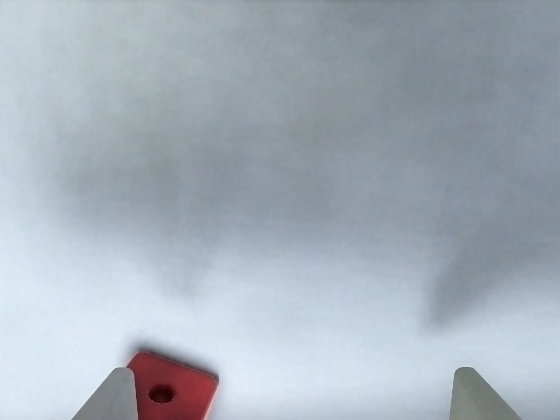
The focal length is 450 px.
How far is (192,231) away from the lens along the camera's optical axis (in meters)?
0.149

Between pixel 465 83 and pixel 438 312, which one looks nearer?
pixel 465 83

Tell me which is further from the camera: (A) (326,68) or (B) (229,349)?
(B) (229,349)

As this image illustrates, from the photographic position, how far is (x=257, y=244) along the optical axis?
5.78 inches

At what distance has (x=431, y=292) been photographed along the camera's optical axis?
0.142 m

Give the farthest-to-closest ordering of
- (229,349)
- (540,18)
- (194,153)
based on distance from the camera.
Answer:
(229,349), (194,153), (540,18)

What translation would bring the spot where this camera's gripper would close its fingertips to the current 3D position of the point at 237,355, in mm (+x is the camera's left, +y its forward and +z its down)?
(19, 48, 5)

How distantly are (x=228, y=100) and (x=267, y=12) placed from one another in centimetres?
2.7

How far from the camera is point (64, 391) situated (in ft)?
0.600

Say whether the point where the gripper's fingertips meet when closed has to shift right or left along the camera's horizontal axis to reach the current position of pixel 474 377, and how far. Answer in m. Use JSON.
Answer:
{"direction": "right", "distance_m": 0.043}

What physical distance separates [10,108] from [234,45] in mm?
78

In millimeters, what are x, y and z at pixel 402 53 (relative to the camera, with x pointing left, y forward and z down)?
(-33, 121, -42)

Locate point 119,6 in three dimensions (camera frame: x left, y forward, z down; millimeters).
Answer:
(46, 129, -59)

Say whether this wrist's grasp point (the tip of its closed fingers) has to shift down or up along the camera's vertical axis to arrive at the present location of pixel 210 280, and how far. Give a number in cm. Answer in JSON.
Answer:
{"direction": "up", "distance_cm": 2.4}

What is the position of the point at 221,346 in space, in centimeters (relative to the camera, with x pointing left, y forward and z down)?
(2.1, 16.2, 4.9)

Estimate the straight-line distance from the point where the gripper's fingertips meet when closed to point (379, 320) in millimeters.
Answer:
46

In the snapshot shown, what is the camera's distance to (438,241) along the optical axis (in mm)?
136

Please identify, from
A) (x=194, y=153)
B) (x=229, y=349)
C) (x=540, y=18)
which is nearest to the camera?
(x=540, y=18)

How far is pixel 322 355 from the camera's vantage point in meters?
0.157

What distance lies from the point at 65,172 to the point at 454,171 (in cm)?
12.4

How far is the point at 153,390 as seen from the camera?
155 mm

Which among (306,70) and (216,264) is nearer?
(306,70)

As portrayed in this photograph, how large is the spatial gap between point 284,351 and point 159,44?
0.109m

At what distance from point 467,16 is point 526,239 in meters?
0.065

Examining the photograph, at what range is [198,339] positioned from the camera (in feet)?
0.536

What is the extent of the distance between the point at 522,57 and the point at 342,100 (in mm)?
47

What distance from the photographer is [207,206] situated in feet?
0.477
